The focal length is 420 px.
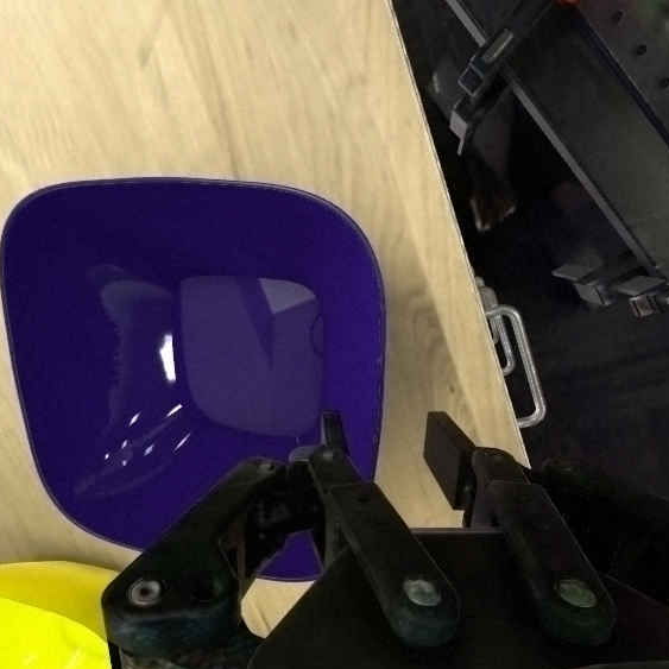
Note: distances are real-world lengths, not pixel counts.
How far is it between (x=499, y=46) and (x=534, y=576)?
30.7 centimetres

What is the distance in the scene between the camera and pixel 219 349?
0.919ft

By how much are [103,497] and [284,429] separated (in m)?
0.121

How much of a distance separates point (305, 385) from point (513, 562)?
0.197 m

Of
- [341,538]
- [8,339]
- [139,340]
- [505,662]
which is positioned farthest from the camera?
[139,340]

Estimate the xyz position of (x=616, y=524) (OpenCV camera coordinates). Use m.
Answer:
(0.074, 0.051, 0.111)

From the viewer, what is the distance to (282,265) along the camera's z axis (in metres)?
0.247

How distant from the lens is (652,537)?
0.098 meters

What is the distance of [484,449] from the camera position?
0.128m

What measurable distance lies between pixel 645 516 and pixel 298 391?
0.200m

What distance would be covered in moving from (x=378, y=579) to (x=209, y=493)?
48 mm

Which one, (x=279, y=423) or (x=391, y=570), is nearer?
(x=391, y=570)

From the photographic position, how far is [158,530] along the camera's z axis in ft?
0.773

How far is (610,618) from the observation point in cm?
6.4

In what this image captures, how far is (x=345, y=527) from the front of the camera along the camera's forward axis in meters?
0.086

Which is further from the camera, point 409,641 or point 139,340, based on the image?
point 139,340

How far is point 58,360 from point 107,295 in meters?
0.047

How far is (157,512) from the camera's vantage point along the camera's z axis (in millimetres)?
246

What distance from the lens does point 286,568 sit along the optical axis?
0.213m

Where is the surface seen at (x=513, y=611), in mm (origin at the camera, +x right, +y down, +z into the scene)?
(31, 49, 71)

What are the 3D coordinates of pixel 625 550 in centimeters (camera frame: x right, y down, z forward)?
(7.2, 5.4, 10.3)

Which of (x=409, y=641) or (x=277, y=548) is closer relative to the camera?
(x=409, y=641)

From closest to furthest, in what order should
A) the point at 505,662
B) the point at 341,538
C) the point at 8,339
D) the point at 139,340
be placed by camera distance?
1. the point at 505,662
2. the point at 341,538
3. the point at 8,339
4. the point at 139,340
